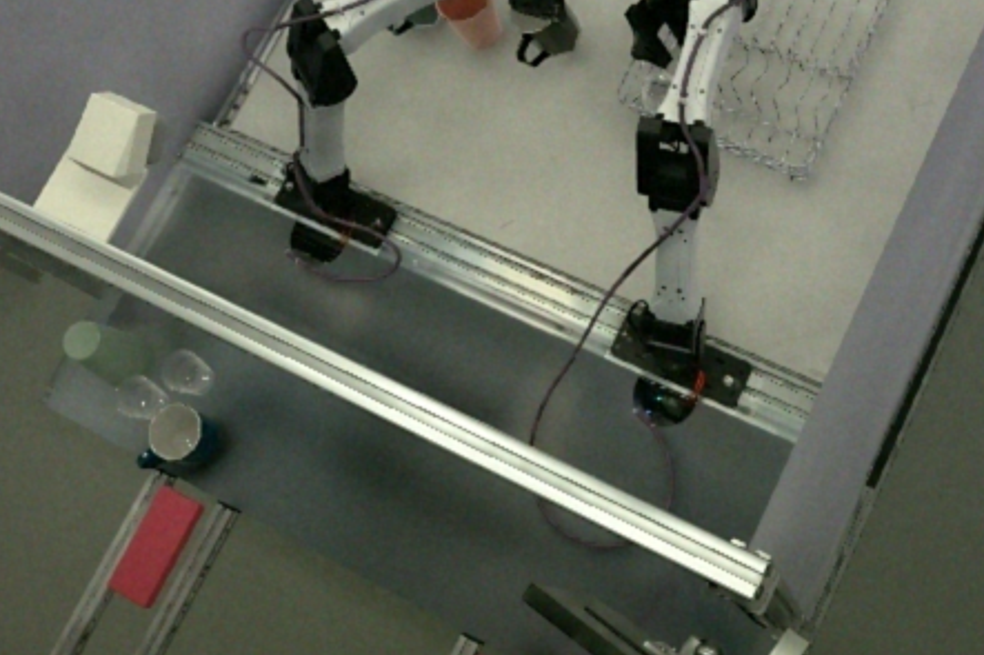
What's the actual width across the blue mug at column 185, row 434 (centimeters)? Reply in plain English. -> Somewhere near 10 cm.
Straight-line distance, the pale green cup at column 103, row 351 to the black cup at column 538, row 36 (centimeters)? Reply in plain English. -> 80 cm or so.
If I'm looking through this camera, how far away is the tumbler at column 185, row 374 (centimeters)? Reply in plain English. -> Maybe 212 cm.
